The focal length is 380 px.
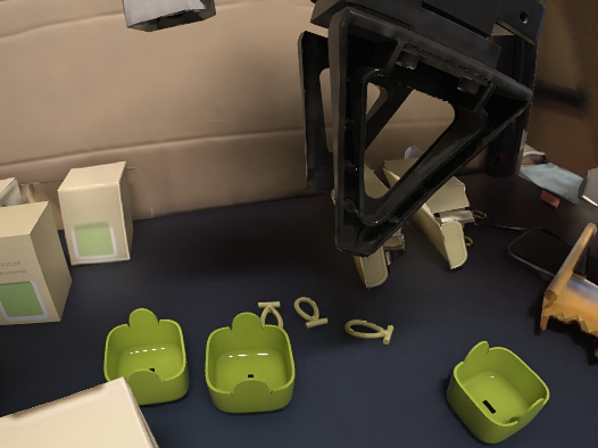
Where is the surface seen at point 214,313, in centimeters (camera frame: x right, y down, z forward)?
(-5.4, 5.8, 23.7)

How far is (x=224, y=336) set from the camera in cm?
19.5

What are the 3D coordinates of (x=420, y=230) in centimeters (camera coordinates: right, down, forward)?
(10.8, 0.6, 32.5)

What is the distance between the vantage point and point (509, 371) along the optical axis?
0.174m

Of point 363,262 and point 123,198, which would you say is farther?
point 123,198

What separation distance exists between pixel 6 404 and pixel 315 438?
167mm

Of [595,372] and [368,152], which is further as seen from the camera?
[368,152]

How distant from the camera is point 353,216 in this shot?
0.126m

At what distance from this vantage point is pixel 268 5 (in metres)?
0.298

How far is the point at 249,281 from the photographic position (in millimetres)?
269

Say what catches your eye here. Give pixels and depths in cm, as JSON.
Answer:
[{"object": "green container", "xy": [142, 354], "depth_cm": 19.6}, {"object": "cream box", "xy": [11, 278], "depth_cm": 18.9}]

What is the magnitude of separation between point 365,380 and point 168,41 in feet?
0.984

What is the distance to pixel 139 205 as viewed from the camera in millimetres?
344

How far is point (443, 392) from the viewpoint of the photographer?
17.9 centimetres

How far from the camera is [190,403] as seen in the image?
0.172 metres

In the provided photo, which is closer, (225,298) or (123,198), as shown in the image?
(225,298)

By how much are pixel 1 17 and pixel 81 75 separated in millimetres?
102

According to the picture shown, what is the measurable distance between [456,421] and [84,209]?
281 millimetres
